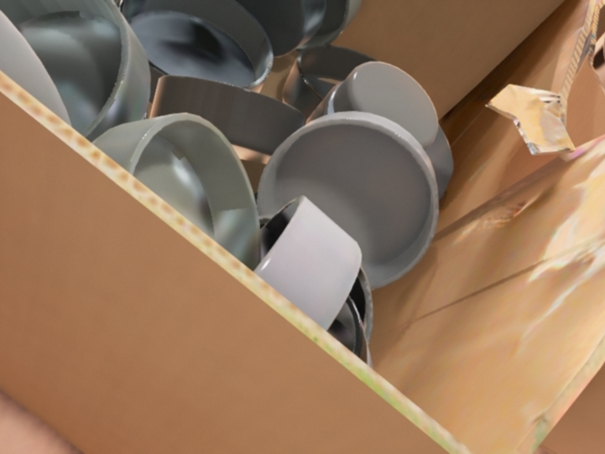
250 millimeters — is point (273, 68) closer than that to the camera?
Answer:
No
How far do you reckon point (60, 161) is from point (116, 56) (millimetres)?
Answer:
160
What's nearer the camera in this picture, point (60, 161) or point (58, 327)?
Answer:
point (60, 161)
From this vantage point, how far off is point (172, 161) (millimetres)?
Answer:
245
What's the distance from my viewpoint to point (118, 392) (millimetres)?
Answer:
195
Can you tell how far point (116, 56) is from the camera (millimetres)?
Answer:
263
